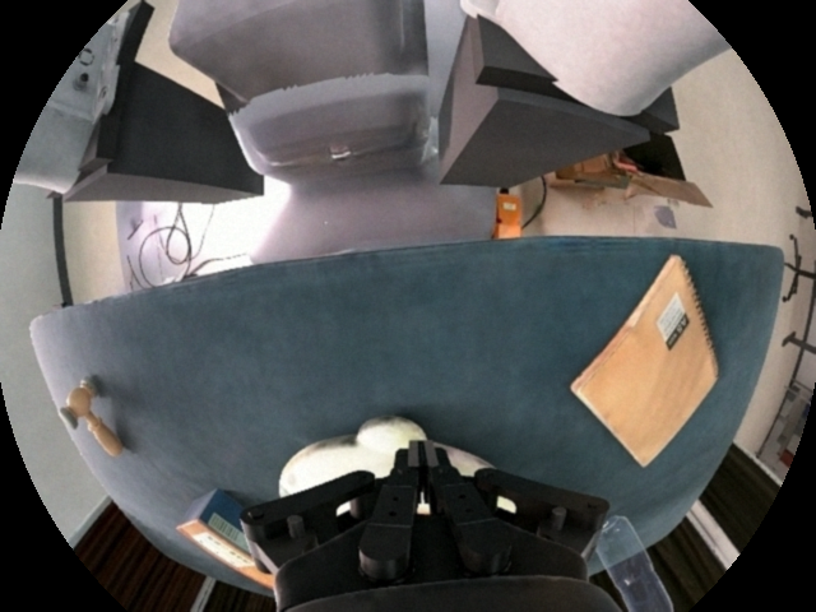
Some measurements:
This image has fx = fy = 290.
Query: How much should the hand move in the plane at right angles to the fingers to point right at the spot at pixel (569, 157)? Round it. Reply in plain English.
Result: You'd go 7 in to the right and 10 in up.
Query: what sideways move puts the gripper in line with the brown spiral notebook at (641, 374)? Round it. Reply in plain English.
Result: 8 in to the right or so.
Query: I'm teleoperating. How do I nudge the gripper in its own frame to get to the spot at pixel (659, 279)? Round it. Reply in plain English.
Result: The TCP reaches the spot at pixel (659, 279) after a tool-frame translation of 8 in to the right, 4 in up and 1 in forward.
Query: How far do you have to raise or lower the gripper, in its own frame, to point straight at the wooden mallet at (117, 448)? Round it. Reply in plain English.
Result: The TCP, moving up or down in the tool frame to center on the wooden mallet at (117, 448), needs to go 4 in down.
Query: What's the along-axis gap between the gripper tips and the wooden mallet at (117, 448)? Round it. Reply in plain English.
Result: The wooden mallet at (117, 448): 3 in.
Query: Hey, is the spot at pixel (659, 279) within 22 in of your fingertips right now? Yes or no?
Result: yes
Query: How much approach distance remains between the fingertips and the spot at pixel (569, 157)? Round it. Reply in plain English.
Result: 3 in or so.
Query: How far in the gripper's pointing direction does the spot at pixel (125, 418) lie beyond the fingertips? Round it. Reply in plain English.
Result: Approximately 3 in.
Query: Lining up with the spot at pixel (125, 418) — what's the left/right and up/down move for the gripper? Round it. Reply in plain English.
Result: 15 in to the left and 2 in down.
